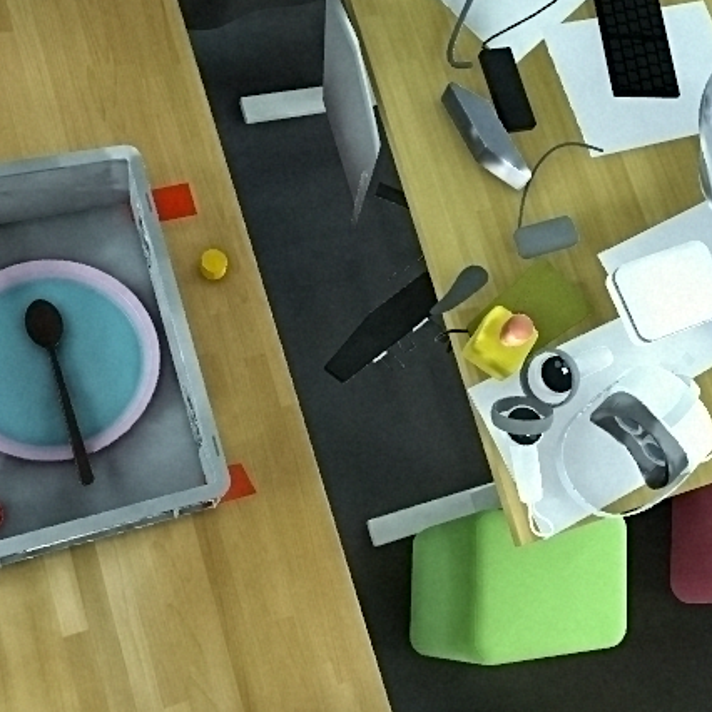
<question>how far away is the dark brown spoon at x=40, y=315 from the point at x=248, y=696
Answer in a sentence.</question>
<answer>My estimate is 479 mm.</answer>
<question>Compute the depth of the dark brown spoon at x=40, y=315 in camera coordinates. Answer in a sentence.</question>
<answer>Its depth is about 996 mm.</answer>
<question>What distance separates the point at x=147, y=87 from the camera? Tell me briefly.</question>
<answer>Somewhere near 1117 mm.</answer>
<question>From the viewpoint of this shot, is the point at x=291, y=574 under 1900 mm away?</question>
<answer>yep</answer>
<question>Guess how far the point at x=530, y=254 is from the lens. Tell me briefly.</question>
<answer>Around 1148 mm.</answer>
